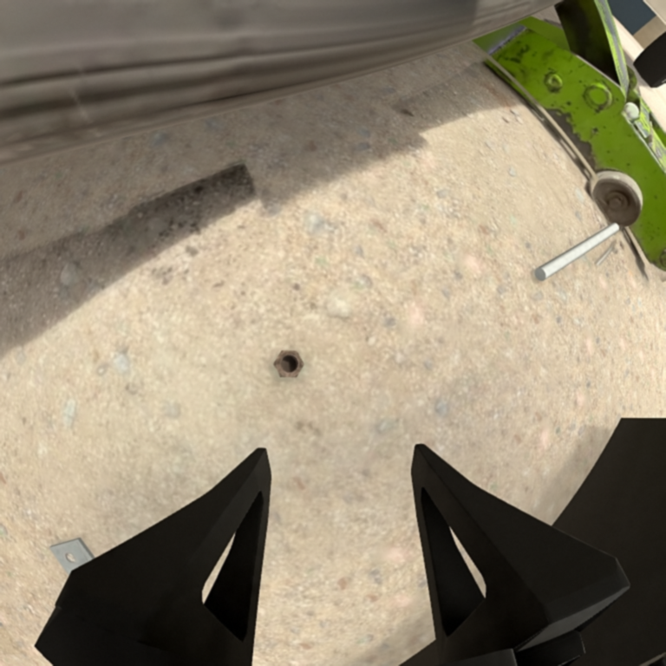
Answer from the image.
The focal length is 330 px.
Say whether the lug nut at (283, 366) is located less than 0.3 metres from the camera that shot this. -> yes
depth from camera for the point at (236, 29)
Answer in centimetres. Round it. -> approximately 9 centimetres
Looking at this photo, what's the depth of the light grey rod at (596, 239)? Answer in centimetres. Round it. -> approximately 34 centimetres
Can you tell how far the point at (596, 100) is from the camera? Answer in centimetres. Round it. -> approximately 30 centimetres
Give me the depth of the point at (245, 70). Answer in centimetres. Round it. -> approximately 11 centimetres
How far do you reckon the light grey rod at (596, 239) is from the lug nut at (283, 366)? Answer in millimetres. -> approximately 434 millimetres
